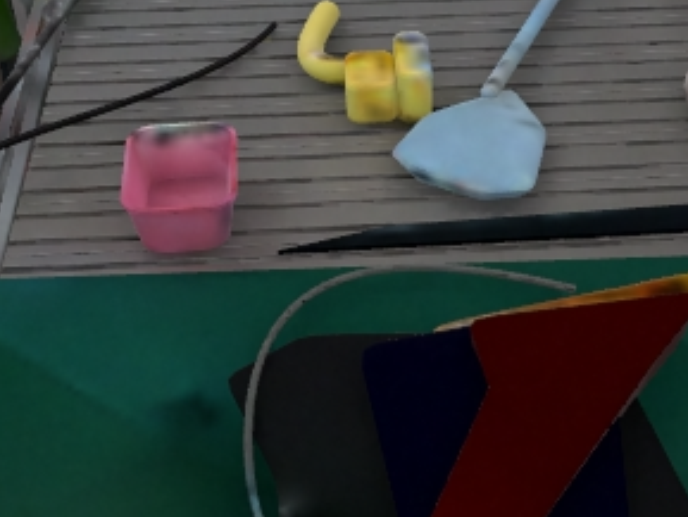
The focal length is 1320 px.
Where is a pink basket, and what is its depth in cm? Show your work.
Location: (174, 194)
Opposite edges: (121, 187), (238, 187)
Size in the image = 238 - 121 = 117 px
Actual size ≈ 8.0 cm
Distance from the camera = focal length × actual size / size in the image = 1320 × 8.0 / 117 = 90.3 cm
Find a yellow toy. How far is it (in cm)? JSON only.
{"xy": [367, 75], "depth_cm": 102.6}
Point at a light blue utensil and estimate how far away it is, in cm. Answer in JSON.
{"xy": [465, 156], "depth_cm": 96.1}
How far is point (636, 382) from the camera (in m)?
0.772
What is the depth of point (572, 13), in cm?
118.8
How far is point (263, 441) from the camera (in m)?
0.764
